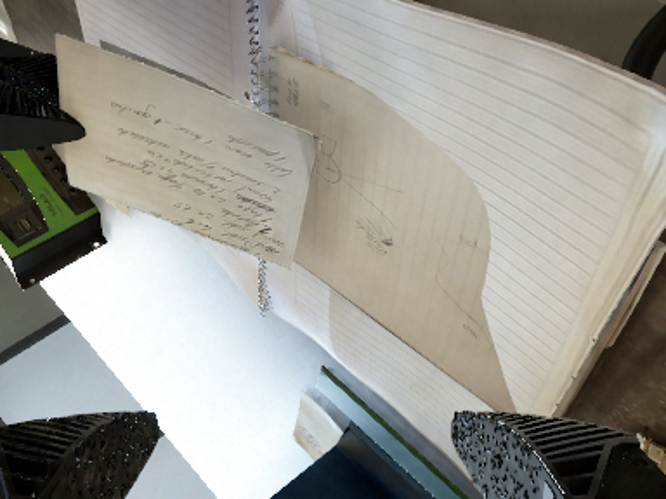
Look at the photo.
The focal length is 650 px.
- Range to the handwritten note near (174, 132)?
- About 34.9 centimetres.
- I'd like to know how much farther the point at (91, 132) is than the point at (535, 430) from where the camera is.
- About 21.3 centimetres.
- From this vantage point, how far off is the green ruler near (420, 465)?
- About 49.1 centimetres.
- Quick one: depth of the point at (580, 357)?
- About 30.2 centimetres.
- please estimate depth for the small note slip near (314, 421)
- About 59.2 centimetres.
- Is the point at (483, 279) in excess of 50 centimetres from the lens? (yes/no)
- No.
